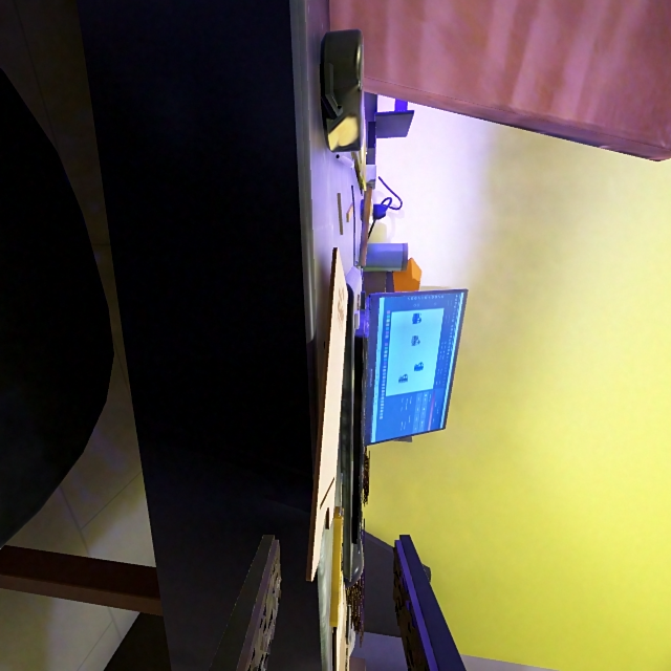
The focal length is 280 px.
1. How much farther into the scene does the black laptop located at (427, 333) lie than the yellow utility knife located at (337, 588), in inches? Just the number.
11.8
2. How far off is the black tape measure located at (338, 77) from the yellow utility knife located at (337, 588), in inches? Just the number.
17.4
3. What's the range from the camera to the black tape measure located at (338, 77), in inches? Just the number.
6.2
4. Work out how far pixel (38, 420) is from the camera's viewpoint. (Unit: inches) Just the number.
10.8
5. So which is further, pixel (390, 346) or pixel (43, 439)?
pixel (390, 346)
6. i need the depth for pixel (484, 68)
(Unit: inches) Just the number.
7.1
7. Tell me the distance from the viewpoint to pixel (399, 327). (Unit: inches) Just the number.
22.5
